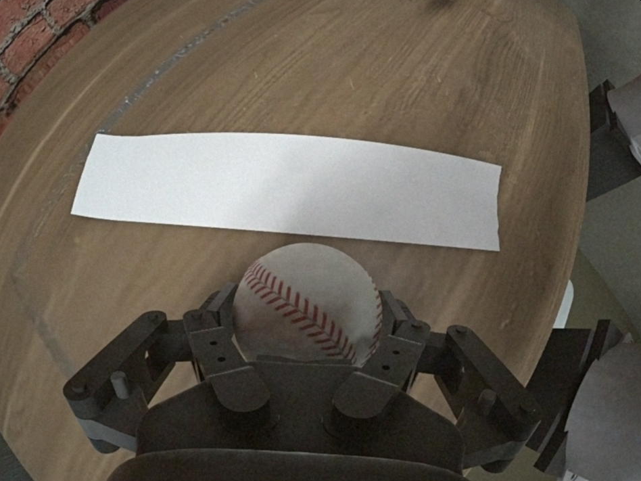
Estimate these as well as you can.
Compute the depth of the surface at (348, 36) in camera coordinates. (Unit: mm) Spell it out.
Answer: two hundred forty-four millimetres
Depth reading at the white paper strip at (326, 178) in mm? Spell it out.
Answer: two hundred one millimetres
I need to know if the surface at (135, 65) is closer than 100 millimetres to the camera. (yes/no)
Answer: no
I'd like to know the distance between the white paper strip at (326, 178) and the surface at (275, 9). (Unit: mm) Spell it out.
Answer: two hundred forty-five millimetres
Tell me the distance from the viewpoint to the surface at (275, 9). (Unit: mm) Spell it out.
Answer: two hundred fifty-three millimetres
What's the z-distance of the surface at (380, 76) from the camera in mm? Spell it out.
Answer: two hundred thirty-one millimetres
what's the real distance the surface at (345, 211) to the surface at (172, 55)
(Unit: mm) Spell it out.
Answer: two hundred fifty-eight millimetres
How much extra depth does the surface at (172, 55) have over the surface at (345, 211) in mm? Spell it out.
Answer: thirty-five millimetres
